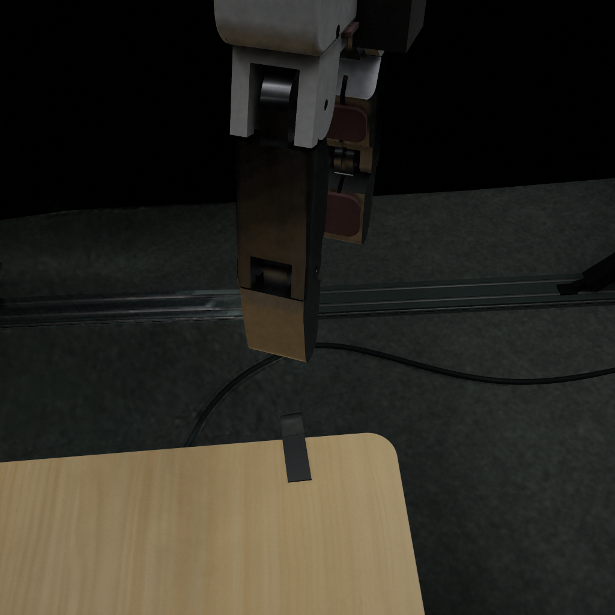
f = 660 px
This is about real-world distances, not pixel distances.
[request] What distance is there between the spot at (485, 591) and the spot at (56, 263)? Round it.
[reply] It comes to 1.2m.
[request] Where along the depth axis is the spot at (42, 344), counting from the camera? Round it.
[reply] The camera is 1.5m from the spot at (42, 344).
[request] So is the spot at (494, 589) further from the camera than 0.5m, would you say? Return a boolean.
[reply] true
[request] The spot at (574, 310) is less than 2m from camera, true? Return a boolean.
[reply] true
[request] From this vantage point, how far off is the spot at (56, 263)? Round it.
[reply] The spot at (56, 263) sits about 1.6m away.
